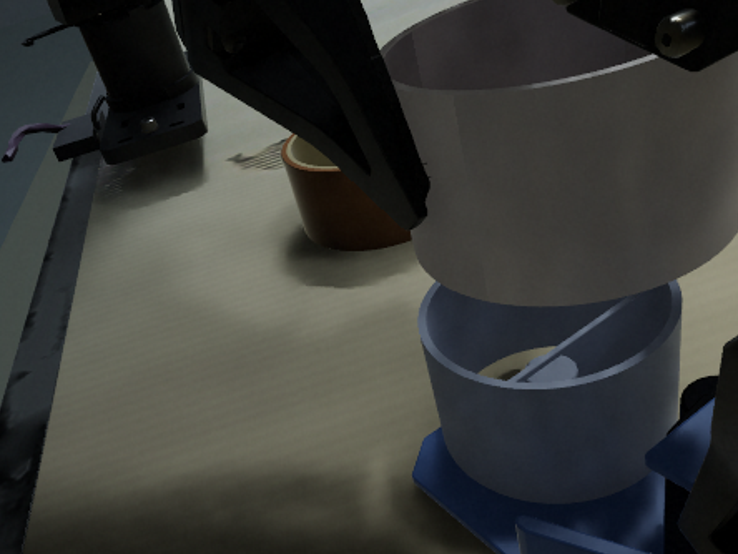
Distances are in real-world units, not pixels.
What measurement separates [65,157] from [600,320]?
0.481 m

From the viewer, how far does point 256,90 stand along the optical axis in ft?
0.610

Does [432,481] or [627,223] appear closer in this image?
[627,223]

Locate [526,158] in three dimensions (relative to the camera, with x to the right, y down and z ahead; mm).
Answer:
(30, -22, 143)

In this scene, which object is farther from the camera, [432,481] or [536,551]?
[432,481]

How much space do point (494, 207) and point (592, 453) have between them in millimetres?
82

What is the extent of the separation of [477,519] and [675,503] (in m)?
0.059

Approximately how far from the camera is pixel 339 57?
5.95 inches

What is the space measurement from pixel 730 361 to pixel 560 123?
0.214 ft

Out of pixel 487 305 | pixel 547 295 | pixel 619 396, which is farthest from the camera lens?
pixel 487 305

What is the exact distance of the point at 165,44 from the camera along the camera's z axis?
524mm

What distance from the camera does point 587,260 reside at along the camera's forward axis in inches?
5.99

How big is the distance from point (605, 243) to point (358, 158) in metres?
0.059

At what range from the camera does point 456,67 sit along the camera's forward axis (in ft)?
0.671

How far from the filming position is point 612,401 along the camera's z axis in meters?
0.185

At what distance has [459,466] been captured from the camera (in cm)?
22.5

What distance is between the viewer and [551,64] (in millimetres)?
210

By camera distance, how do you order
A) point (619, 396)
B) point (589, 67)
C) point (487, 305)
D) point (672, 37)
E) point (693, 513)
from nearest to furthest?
point (672, 37) < point (693, 513) < point (619, 396) < point (589, 67) < point (487, 305)

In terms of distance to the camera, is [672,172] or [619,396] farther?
[619,396]

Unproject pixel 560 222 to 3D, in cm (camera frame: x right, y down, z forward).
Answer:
(3.8, -1.1, 14.8)

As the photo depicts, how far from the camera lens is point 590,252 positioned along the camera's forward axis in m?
0.151

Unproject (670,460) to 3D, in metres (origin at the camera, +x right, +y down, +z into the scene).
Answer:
(0.063, 0.039, 0.152)
